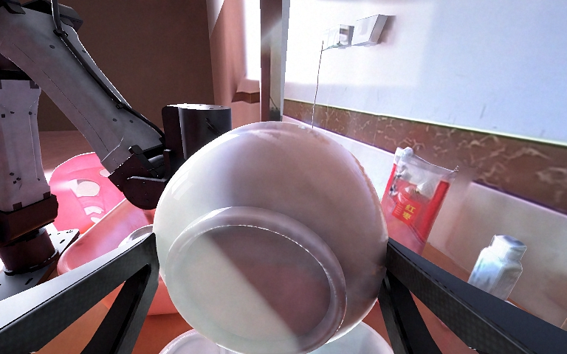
| range to the spot at (x=97, y=248) from gripper tips | 39.3 centimetres |
| the spot at (x=18, y=21) vertical misalignment, end effector frame | 10.4 centimetres up |
| the spot at (x=514, y=278) vertical offset from gripper line, end-effector frame | 20.5 centimetres down |
| the spot at (x=514, y=278) forward offset from fingertips along the gripper's axis | 13.3 centimetres |
